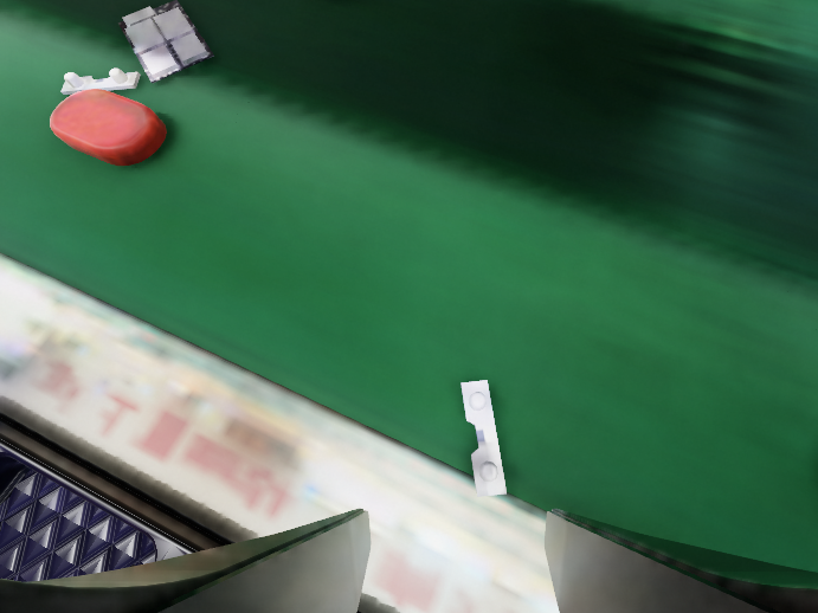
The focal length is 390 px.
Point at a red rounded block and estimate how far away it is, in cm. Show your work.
Location: (103, 118)
Edge pixels: (57, 106), (159, 147)
Size in pixels = √((159 − 57)² + (147 − 106)²) = 110 px
True size ≈ 5.6 cm
Distance = focal length × true size ÷ size in pixels = 390 × 5.6 ÷ 110 = 19.9 cm
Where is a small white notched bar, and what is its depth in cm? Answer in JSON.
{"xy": [475, 406], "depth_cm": 14.9}
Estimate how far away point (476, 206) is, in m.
0.19
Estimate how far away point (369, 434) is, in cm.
15.3
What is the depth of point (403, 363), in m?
0.16
